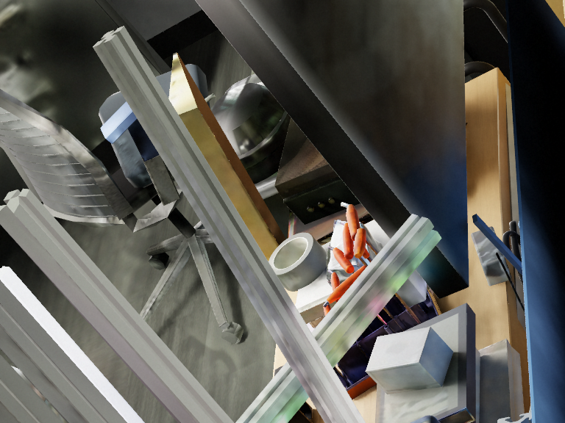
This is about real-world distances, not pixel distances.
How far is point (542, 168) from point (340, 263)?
0.726 metres

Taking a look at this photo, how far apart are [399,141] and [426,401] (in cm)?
51.8

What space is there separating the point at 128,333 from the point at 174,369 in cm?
5.8

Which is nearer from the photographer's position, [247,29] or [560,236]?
[247,29]

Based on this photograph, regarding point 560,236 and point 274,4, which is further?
point 560,236

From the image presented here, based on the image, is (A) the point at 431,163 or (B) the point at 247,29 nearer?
(B) the point at 247,29

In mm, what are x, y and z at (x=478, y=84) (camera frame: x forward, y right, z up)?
(3927, 398, 259)

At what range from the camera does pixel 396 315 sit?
11.366 ft

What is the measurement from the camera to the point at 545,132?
2824 millimetres

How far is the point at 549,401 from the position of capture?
2.326 m

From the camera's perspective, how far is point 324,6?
265.9 centimetres

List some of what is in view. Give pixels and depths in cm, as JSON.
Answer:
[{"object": "small white box", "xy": [413, 352], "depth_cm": 301.1}]

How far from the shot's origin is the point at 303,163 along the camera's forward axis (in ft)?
12.258

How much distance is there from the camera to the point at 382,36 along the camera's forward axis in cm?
281.8

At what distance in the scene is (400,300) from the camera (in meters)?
3.379

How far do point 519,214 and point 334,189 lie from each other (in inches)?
46.47

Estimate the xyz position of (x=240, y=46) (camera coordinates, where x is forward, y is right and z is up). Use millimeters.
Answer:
(2448, -54, 209)

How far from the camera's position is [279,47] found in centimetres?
245.4
